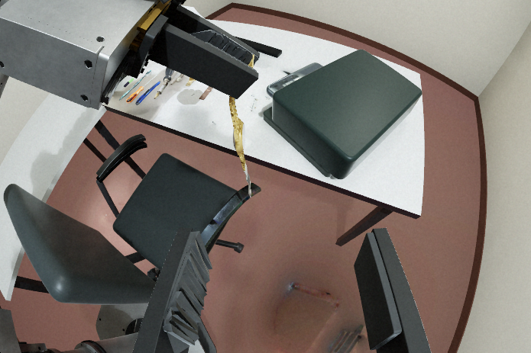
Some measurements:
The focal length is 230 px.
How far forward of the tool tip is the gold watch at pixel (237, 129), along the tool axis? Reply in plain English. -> Close to 15.5 cm.
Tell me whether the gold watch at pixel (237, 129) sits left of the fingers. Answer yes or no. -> Yes
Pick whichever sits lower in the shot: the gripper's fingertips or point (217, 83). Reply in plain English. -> The gripper's fingertips are lower in the shot.
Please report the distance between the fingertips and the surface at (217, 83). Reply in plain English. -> 12.9 cm away.
